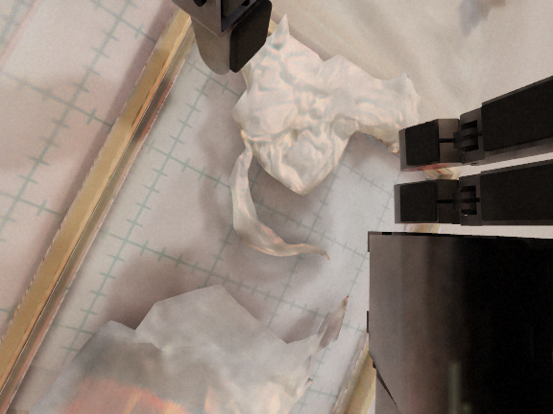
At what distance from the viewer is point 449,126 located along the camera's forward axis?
0.492 ft

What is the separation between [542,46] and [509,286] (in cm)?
37.1

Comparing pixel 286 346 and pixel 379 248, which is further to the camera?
pixel 286 346

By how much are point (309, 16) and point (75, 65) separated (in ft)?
0.45

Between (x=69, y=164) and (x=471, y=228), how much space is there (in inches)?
11.81

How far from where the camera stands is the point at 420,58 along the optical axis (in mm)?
223

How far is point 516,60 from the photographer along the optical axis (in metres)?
0.27

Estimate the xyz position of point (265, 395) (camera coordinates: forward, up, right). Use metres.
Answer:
(0.161, -0.106, -0.007)

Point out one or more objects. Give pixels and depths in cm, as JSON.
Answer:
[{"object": "crumpled tissue", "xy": [295, 124], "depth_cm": 16.3}]

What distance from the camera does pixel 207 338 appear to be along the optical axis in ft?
0.46

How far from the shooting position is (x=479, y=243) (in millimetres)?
32

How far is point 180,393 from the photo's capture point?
0.14m

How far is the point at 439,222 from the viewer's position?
0.15 m

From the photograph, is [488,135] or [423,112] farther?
[423,112]

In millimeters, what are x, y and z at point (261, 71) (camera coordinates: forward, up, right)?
(150, 71, -8)

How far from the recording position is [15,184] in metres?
0.12

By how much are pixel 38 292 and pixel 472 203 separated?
200mm

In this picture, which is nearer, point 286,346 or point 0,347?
point 0,347
